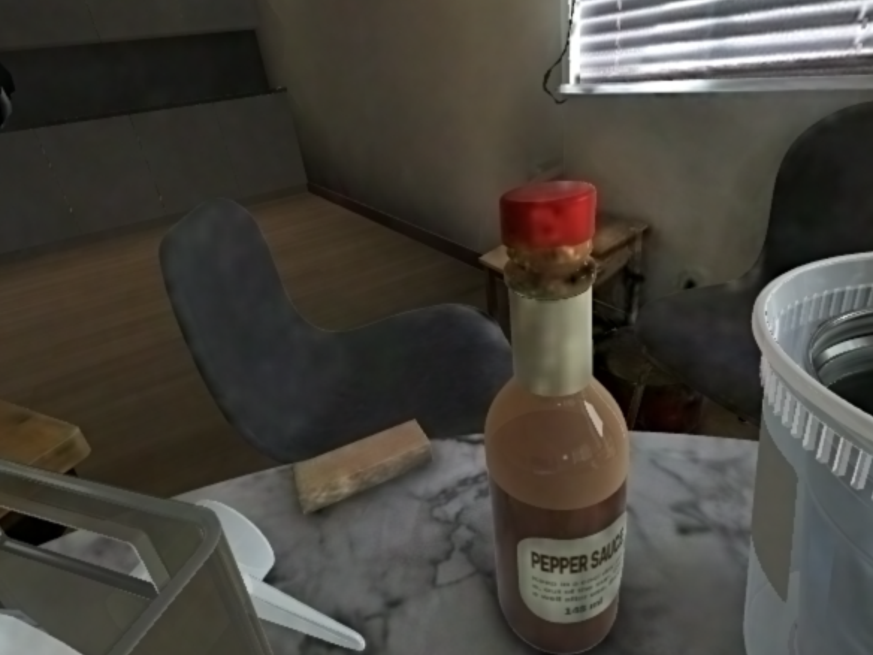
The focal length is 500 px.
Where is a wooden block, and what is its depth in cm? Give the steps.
Pixel: (340, 474)
Edge pixels: (297, 490), (427, 438)
Apparent size = sqrt((427 - 297)^2 + (490 - 438)^2) = 140 px
Real size: about 7.5 cm
Distance from the camera = focal length * real size / apparent size = 500 * 7.5 / 140 = 26.8 cm
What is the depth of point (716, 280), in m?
1.392
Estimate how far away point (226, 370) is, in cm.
67.4
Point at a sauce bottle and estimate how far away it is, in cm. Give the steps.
Pixel: (556, 576)
Edge pixels: (485, 455), (629, 442)
Apparent size = sqrt((629 - 485)^2 + (455 - 442)^2) = 145 px
Real size: about 4.6 cm
Distance from the camera = focal length * real size / apparent size = 500 * 4.6 / 145 = 15.9 cm
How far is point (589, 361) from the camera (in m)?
0.150
